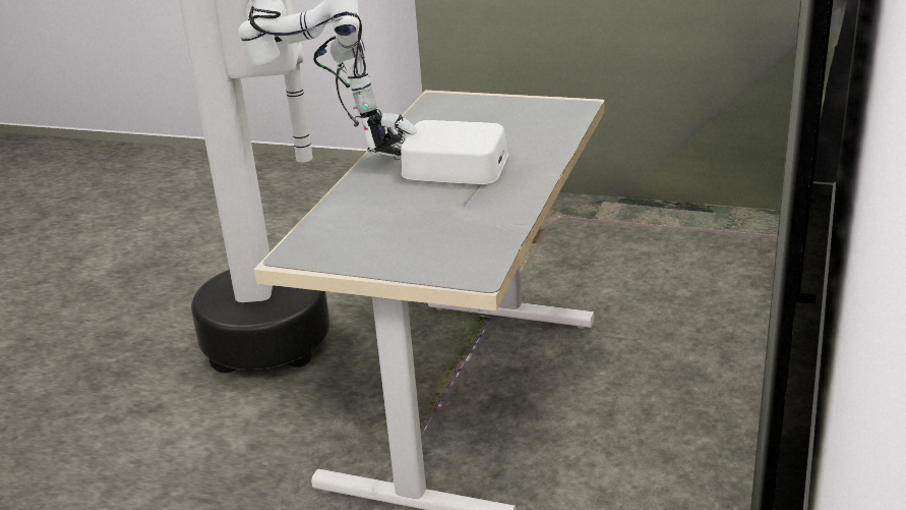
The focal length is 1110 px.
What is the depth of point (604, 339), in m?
3.69
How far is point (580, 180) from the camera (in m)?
4.60
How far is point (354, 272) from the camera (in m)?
2.64
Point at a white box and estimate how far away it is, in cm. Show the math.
Pixel: (463, 150)
Endpoints: (401, 149), (508, 154)
Apparent size = sqrt((508 - 401)^2 + (154 - 149)^2) = 107 px
Physical size: about 30.1 cm
Distance from the camera = focal length * physical size / apparent size = 1110 * 30.1 / 107 = 312.3 cm
